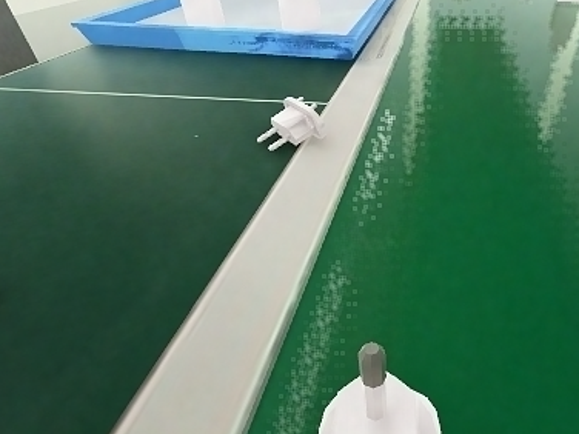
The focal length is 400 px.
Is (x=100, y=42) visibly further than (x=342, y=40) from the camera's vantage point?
Yes

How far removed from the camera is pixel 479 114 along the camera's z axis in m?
0.316

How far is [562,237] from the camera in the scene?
0.179 metres

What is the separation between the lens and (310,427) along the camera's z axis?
5.05 inches

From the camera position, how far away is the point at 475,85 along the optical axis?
373 mm

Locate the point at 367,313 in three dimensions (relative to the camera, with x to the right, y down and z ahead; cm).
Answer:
(3.5, 4.1, 16.3)

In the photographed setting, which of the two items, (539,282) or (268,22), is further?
(268,22)

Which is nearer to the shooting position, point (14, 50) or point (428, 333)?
point (428, 333)

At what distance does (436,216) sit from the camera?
21.1 cm

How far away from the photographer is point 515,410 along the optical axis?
115 mm

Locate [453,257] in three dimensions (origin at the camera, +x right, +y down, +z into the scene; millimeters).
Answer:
(82, 20, 181)

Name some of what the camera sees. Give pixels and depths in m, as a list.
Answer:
- white charger housing (208, 5): 0.585 m
- blue tray (342, 0): 0.731 m

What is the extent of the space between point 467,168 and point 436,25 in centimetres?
44.4

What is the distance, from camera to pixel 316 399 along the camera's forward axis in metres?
0.136

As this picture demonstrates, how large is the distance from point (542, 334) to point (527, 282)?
3.0cm

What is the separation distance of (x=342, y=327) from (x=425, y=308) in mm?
37

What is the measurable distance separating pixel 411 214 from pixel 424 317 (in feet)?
0.248

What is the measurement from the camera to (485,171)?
0.242 meters
